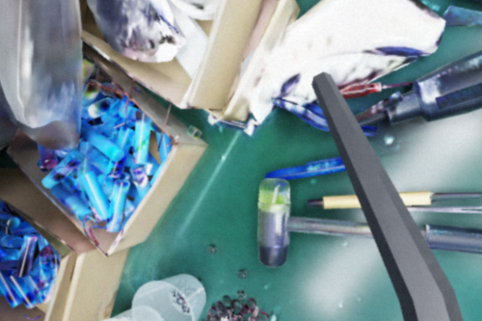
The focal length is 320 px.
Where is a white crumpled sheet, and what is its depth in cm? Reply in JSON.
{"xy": [355, 38], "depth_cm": 26.6}
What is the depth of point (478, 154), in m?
0.261
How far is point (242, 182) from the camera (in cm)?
32.6
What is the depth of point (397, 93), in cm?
24.5
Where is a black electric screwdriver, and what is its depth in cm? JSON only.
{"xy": [462, 77], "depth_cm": 22.5}
